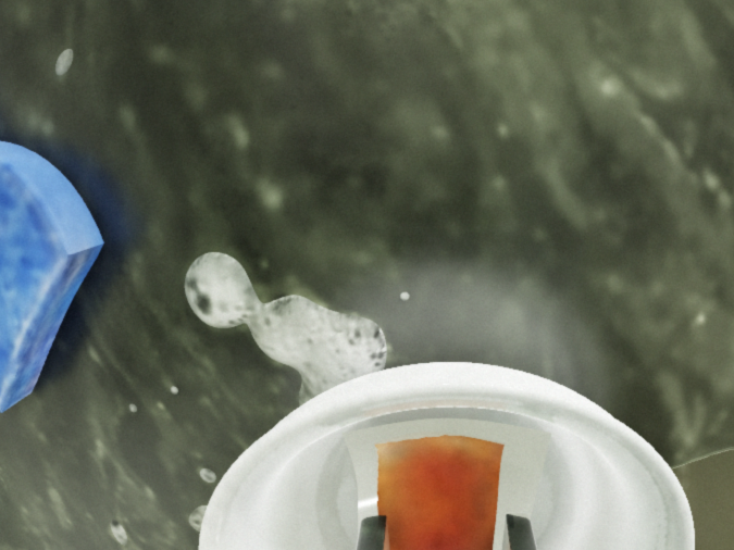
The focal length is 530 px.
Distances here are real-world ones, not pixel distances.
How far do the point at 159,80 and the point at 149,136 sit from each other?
0.052ft

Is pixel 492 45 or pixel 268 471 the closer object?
pixel 268 471

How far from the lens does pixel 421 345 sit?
5.66 inches

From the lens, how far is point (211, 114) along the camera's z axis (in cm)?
13.8

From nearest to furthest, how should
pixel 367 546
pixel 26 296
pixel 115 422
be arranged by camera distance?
pixel 367 546 < pixel 26 296 < pixel 115 422

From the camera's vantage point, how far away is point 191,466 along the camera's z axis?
0.16 m

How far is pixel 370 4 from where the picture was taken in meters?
0.13

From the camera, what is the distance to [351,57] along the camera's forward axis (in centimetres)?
13.0

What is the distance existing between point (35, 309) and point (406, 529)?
0.396ft

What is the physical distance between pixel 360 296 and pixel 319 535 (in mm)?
76

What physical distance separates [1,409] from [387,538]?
132mm

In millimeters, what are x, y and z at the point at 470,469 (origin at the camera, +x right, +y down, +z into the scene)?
(24, 46, 118)

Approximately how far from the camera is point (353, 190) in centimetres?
13.8

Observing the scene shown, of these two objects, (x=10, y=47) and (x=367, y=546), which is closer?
(x=367, y=546)

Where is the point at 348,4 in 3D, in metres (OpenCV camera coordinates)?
(-0.007, -0.070, 0.128)

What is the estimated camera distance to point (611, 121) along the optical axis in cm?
12.5

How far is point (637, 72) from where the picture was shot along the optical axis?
0.398 feet

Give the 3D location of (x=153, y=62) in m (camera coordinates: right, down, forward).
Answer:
(-0.062, -0.060, 0.137)

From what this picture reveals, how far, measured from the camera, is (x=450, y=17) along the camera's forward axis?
0.411 feet

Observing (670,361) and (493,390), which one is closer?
(493,390)

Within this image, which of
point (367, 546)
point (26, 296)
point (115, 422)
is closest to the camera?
point (367, 546)

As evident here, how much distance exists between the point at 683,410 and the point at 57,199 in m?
0.20

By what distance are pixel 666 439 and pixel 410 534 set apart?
0.08 meters
